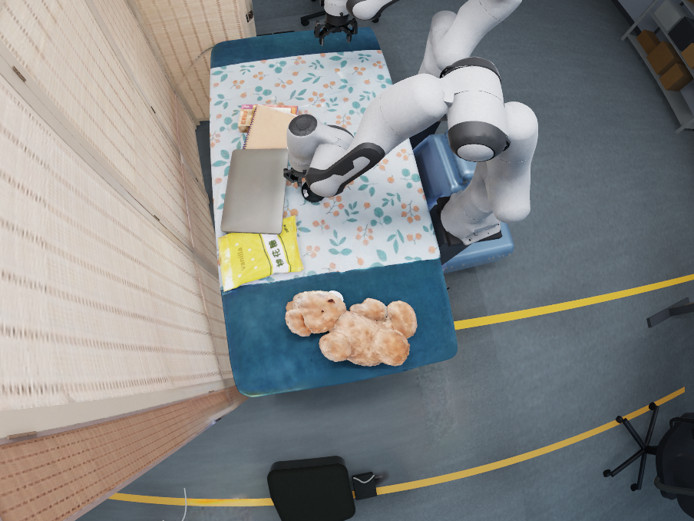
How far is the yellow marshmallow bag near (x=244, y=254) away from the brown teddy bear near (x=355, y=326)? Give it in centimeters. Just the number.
41.1

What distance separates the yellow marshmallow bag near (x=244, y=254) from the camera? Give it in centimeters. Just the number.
114.2

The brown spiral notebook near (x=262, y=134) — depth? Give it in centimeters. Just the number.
122.5

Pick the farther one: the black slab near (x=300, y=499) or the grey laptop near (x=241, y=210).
black slab

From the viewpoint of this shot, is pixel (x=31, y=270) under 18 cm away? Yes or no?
No

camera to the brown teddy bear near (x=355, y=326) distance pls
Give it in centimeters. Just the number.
105.1

